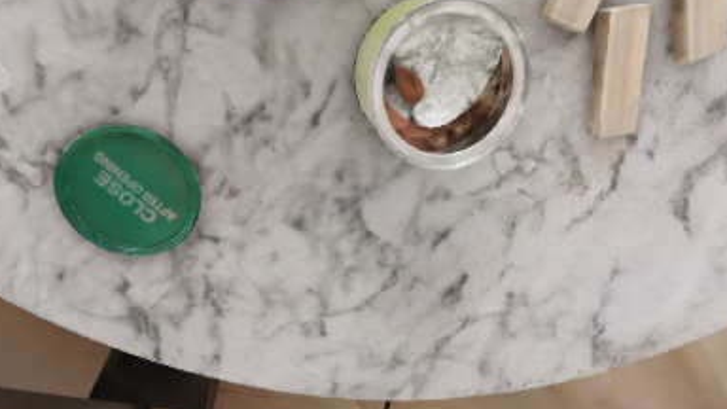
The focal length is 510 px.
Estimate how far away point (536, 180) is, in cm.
36.1
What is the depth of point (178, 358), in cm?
39.5
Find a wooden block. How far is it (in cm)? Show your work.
Pixel: (610, 44)
Edge pixels: (613, 135), (624, 5)
Size in pixels = √((624 − 613)² + (135 − 5)²) = 130 px
True size ≈ 7.6 cm
Distance = focal length × true size / size in pixels = 510 × 7.6 / 130 = 29.8 cm
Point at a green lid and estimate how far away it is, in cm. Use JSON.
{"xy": [141, 178], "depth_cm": 32.3}
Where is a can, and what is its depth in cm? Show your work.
Pixel: (419, 35)
Edge pixels: (354, 82), (530, 82)
Size in pixels = 530 − 354 = 176 px
True size ≈ 9.6 cm
Distance = focal length × true size / size in pixels = 510 × 9.6 / 176 = 27.8 cm
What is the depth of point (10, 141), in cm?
30.7
